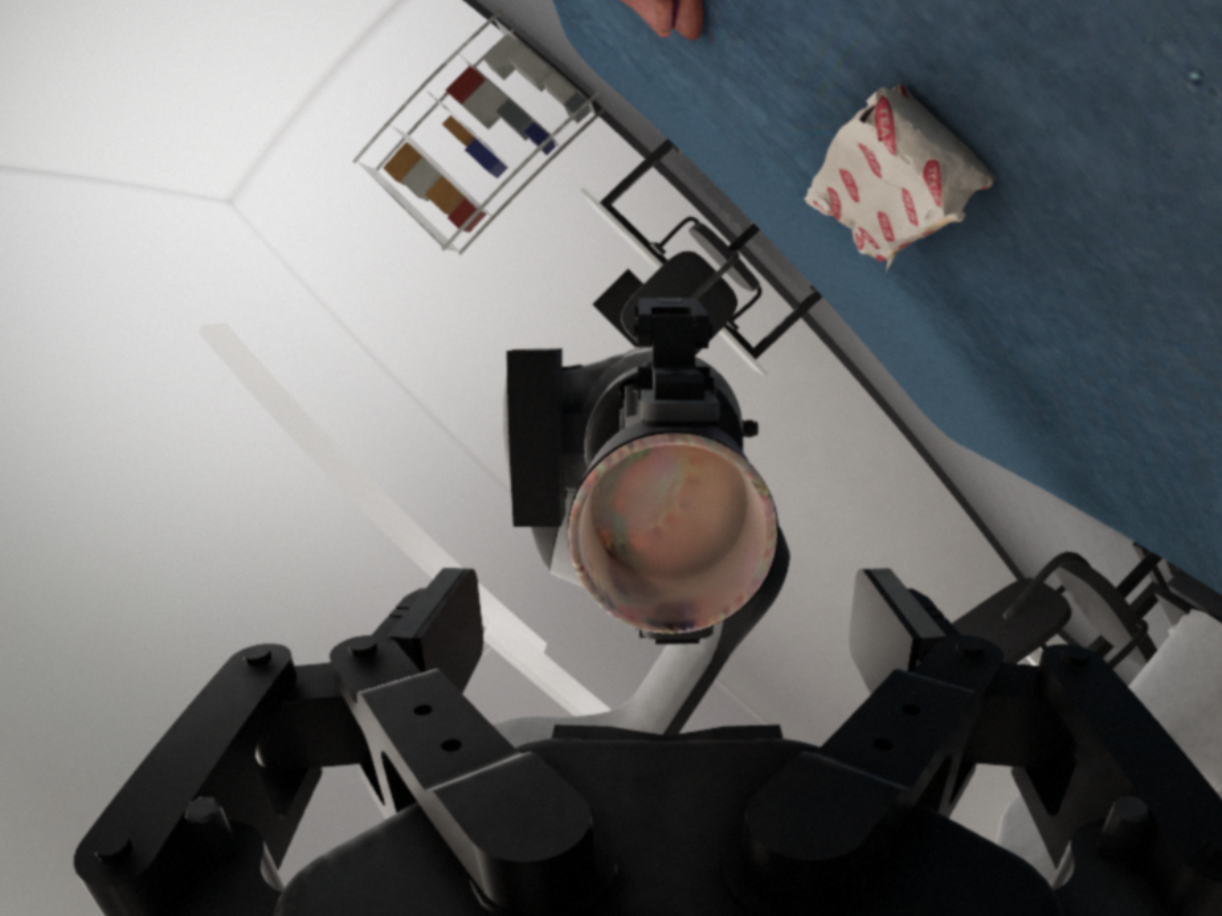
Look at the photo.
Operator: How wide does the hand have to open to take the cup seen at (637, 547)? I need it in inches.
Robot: 2.3 in
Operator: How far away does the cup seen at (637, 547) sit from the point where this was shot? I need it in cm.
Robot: 21.7 cm
